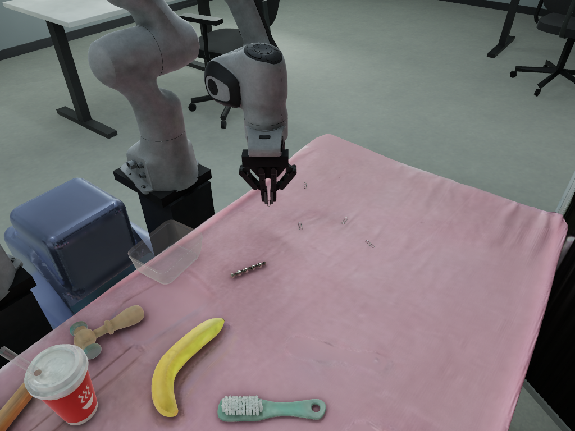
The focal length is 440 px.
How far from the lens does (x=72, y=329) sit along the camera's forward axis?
2.573 feet

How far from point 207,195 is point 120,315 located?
1.556ft

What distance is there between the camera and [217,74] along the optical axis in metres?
0.824

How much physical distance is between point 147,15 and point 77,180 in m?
0.474

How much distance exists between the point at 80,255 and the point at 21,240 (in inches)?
6.81

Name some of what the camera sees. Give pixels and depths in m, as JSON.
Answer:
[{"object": "green brush", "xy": [251, 404], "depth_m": 0.698}, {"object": "beige toy hammer", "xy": [85, 334], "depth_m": 0.769}, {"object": "clear plastic box", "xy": [174, 253], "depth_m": 0.975}, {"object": "yellow banana", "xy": [184, 348], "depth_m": 0.748}]

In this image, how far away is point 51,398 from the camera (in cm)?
60.0

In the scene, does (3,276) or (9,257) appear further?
(9,257)

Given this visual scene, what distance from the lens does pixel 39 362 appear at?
0.628 meters

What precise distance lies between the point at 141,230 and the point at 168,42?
78.8 cm

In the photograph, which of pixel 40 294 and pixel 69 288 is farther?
pixel 40 294

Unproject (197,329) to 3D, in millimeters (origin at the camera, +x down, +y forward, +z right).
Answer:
(203, 779, -160)

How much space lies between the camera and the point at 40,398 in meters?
0.599

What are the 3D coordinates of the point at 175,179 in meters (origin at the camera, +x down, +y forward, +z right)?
(-0.090, 1.111, -0.284)

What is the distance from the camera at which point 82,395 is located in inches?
25.35

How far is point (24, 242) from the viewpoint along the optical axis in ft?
3.501

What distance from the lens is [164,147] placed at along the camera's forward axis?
3.466ft

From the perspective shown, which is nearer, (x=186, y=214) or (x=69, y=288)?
(x=69, y=288)
